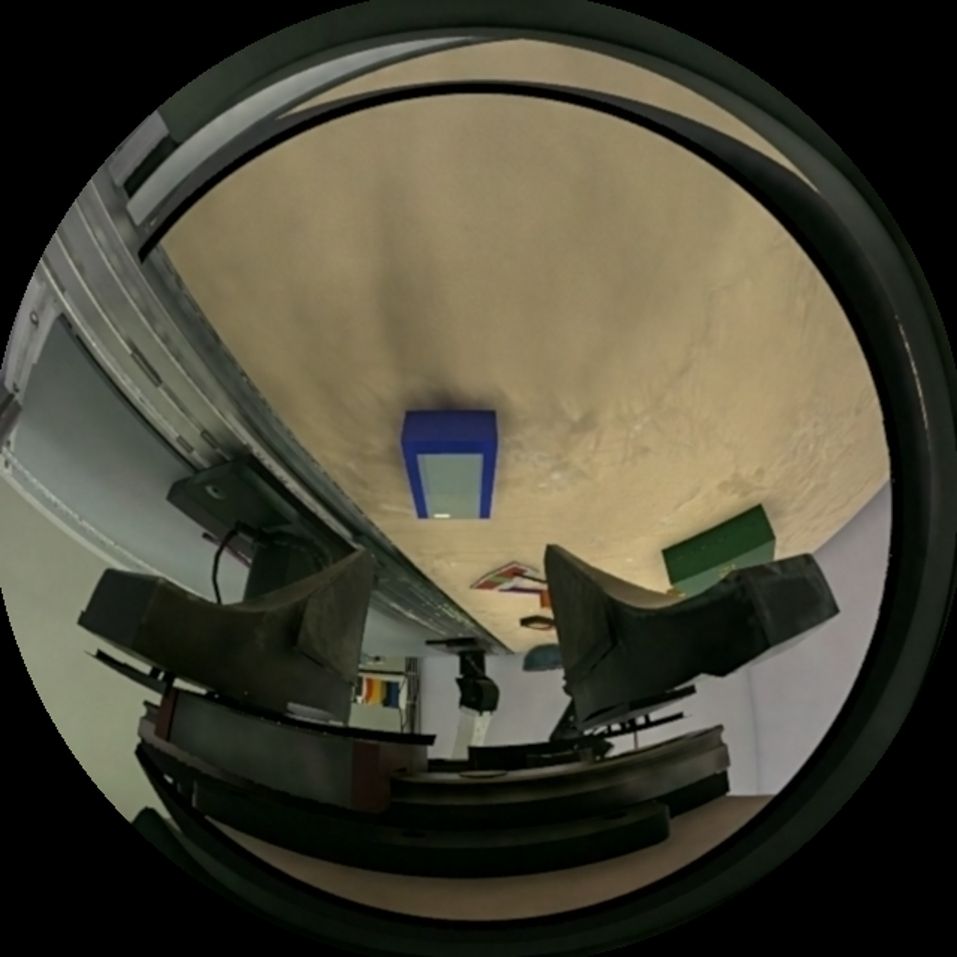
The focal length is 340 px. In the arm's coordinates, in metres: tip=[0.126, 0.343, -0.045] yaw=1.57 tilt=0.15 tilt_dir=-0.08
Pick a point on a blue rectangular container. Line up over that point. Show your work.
Blue rectangular container: pixel (434, 473)
Going straight down, the gripper lands at: (457, 462)
Offset right in the image ≈ -0.012 m
Offset up in the image ≈ -0.009 m
Image right, in the arm's axes = (cos(yaw), sin(yaw)) = (cos(1.57), sin(1.57)) = (0.001, 1.000)
Image up, in the arm's axes = (-sin(yaw), cos(yaw)) = (-1.000, 0.001)
Move = offset right × image right + offset up × image up = -0.012 × (0.001, 1.000) + (-0.009) × (-1.000, 0.001) = (0.009, -0.012) m
New position = tip + move = (0.126, 0.343) + (0.009, -0.012) = (0.135, 0.331) m
Length of the move = √(0.009² + (-0.012)²) = 0.015 m
Lined up before the move (within 0.02 m)? 0.015 < 0.02, so yes
